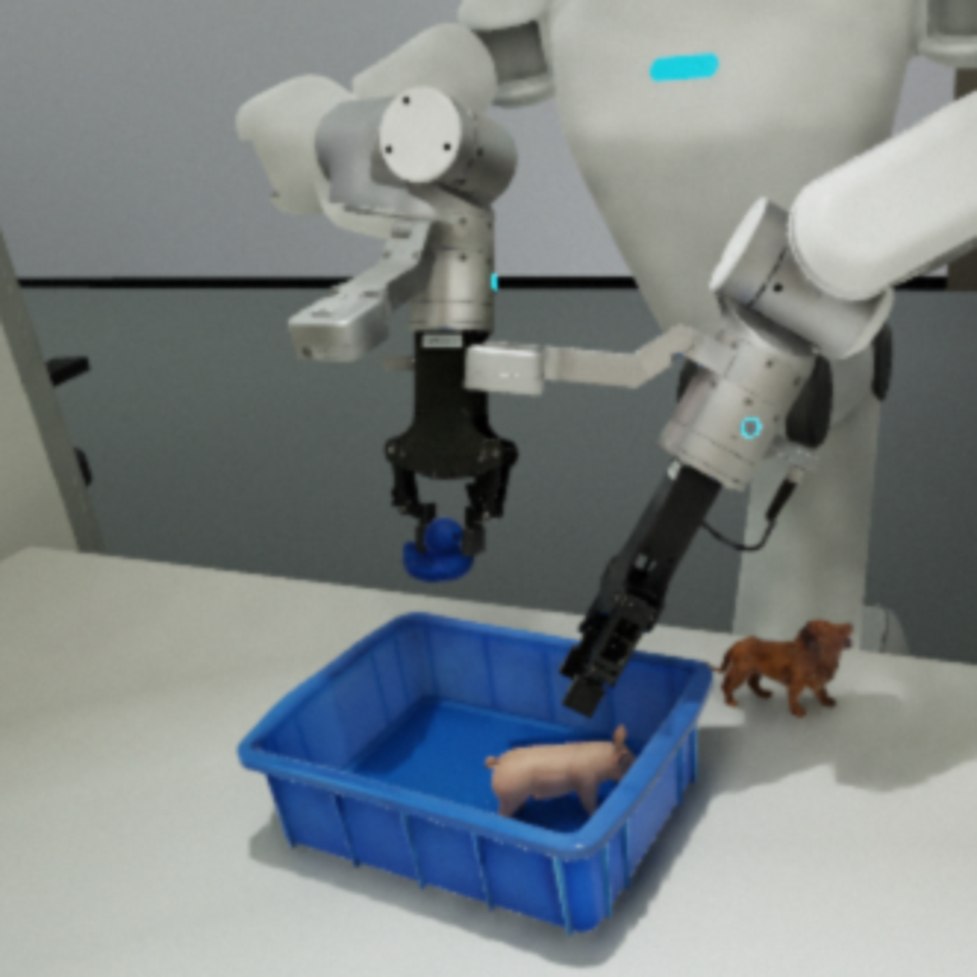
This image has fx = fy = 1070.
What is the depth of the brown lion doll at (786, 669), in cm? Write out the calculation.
Real size ≈ 5.5 cm
Edge pixels: (779, 641), (798, 717)
Size in pixels = sqrt((798 - 779)^2 + (717 - 641)^2) = 78 px
Depth = focal length * real size / size in pixels = 1070 * 5.5 / 78 = 75.4 cm
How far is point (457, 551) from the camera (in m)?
0.736
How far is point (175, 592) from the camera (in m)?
0.988
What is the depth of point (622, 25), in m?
0.950
